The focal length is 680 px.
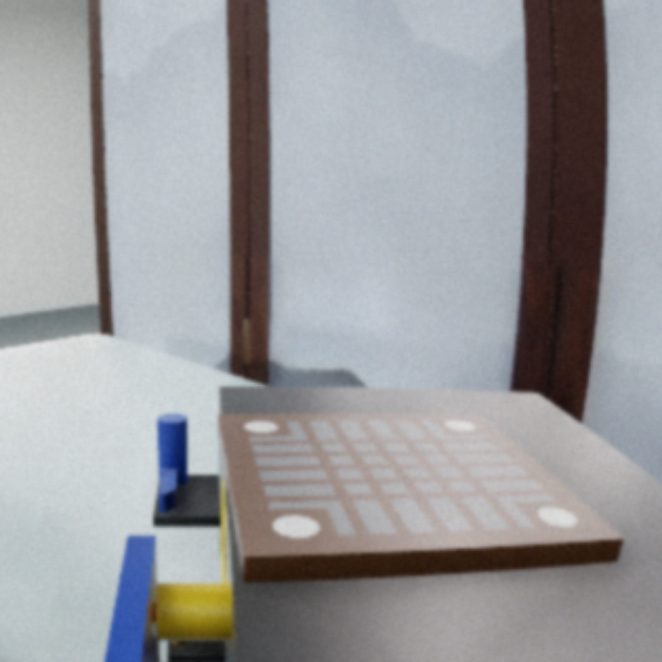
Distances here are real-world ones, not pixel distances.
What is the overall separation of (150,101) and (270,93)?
1.131 ft

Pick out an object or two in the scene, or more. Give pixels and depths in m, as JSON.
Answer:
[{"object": "brown square plate", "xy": [324, 513], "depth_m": 0.193}]

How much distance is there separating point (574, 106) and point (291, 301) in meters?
0.472

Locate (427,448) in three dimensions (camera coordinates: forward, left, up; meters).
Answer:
(0.253, -0.037, -0.043)

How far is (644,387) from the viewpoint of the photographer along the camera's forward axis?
1.754 ft

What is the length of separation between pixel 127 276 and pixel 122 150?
248mm

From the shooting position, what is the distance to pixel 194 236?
1.075m

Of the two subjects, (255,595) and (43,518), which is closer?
(255,595)

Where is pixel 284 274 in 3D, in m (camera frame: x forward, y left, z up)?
(0.912, 0.060, 0.075)

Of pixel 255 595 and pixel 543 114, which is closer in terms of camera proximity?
pixel 255 595

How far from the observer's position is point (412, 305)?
2.391ft

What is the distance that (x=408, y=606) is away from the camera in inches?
6.39

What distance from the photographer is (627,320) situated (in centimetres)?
54.1

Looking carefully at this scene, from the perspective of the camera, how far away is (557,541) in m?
0.187

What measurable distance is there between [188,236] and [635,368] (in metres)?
0.753

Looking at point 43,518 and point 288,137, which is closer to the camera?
point 43,518

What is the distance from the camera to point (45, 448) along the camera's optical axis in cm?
57.0

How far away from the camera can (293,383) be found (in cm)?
91.9
